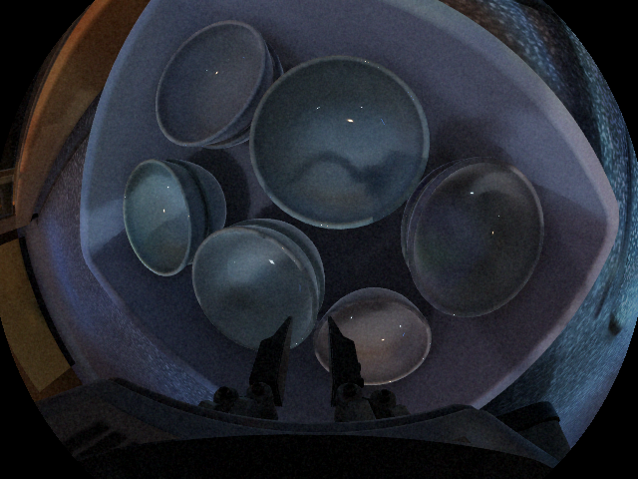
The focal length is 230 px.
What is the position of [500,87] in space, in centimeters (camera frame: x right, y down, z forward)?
(9.4, -7.8, 7.0)

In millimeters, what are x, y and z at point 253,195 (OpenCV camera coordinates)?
(-69, -47, 229)

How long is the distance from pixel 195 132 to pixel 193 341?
19.2 centimetres

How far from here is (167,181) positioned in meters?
0.201

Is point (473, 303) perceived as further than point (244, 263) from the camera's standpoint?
No

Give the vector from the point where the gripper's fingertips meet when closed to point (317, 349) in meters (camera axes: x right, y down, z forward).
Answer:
(0.004, 0.056, 0.063)

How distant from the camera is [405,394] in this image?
17.9cm

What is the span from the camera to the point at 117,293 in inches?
6.18

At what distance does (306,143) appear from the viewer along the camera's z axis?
169 millimetres

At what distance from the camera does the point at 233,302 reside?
20.9 cm

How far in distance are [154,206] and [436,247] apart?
0.293 m

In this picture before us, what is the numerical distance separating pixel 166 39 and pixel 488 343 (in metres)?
0.372

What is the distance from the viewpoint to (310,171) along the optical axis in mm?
174

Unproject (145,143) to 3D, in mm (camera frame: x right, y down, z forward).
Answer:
(-175, -97, 166)

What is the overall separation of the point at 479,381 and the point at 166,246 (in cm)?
32.6

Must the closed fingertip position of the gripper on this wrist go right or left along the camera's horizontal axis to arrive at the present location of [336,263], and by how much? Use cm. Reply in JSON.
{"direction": "right", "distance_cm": 2.4}

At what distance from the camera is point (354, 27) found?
93 mm

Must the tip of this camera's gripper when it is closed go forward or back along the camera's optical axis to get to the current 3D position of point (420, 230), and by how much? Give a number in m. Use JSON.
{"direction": "forward", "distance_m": 0.025}

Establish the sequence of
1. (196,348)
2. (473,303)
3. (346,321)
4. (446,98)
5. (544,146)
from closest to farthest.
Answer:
(544,146) → (446,98) → (473,303) → (196,348) → (346,321)

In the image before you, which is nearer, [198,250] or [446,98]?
[446,98]

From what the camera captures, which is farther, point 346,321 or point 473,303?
point 346,321

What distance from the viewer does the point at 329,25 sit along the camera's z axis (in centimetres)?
9.9

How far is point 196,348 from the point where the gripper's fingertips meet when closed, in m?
0.121

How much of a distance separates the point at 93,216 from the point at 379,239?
0.983 ft

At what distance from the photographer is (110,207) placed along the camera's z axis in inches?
6.48

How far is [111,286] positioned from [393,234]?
11.56 inches

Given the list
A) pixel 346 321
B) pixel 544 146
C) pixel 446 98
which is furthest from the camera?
pixel 346 321
